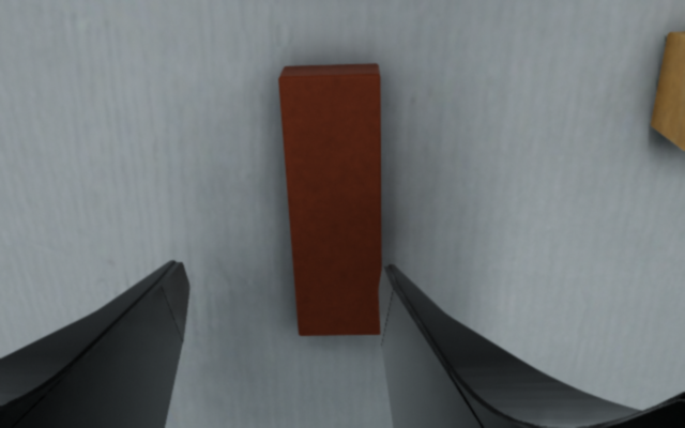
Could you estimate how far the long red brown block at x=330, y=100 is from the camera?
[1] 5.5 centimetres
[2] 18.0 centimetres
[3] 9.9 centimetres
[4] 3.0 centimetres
2
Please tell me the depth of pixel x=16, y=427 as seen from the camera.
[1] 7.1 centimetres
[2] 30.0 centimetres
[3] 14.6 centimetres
1
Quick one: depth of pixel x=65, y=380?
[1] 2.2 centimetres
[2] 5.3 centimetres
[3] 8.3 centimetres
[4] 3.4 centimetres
3
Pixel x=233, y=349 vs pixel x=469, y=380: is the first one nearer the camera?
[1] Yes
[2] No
2
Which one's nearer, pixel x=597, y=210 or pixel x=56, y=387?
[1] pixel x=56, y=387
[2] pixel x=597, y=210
1
